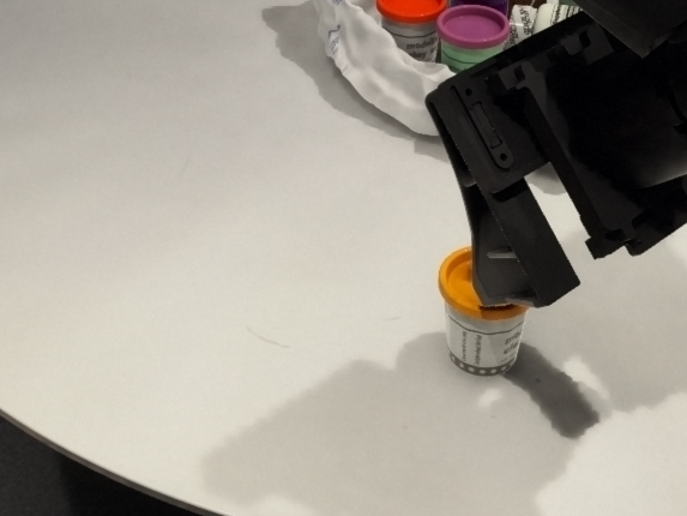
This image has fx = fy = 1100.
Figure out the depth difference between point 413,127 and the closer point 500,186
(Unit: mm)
About 300 mm
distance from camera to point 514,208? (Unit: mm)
About 455 mm
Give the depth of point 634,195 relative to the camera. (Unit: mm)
About 454 mm
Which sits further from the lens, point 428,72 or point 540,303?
Point 428,72
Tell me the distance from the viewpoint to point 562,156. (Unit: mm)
About 443 mm
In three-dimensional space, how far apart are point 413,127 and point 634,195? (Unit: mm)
About 307 mm
